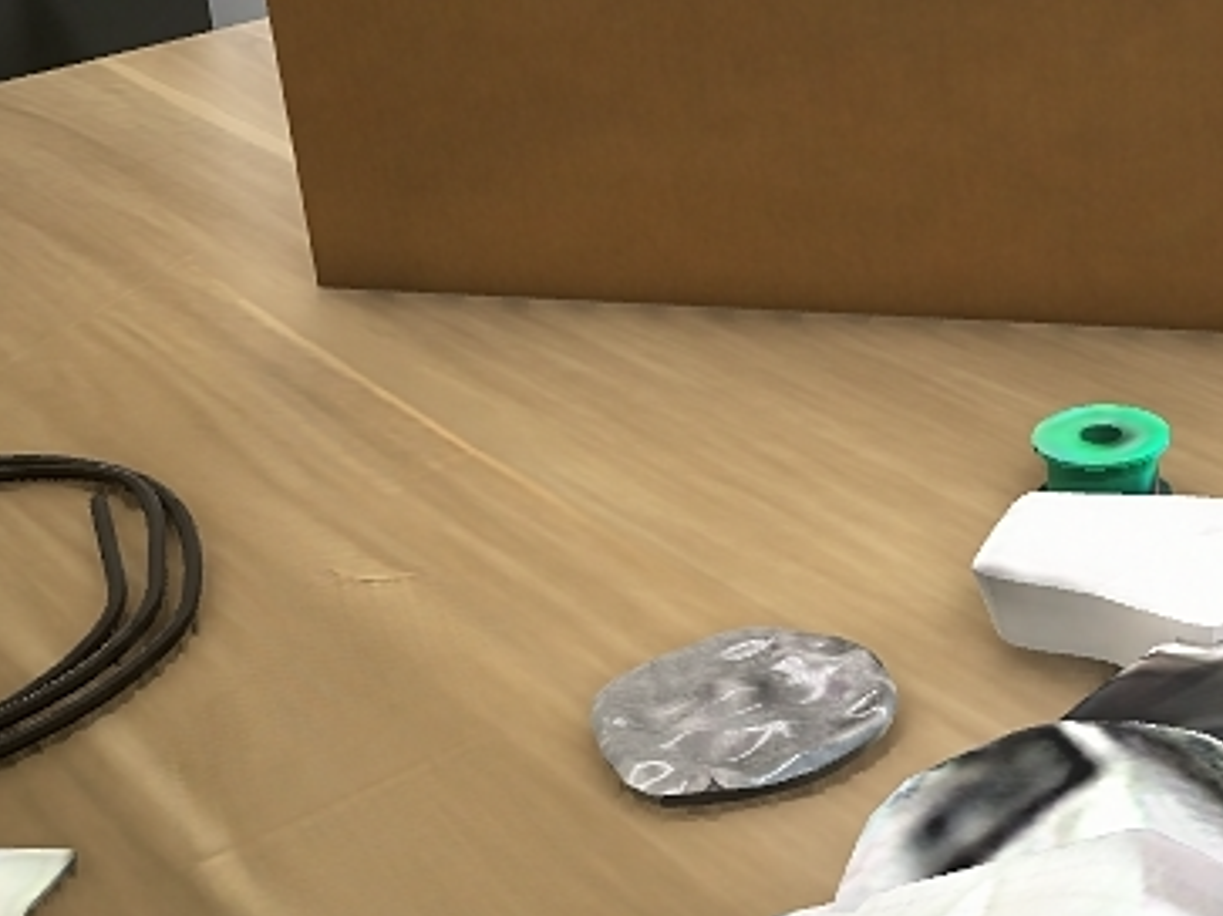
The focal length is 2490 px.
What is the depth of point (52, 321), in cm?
104.0
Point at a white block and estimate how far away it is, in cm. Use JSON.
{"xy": [1194, 553], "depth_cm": 72.8}
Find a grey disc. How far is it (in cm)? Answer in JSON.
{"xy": [790, 685], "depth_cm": 70.9}
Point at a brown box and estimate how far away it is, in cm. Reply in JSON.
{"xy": [988, 82], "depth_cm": 92.6}
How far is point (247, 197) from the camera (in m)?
1.173
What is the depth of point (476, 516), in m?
0.838
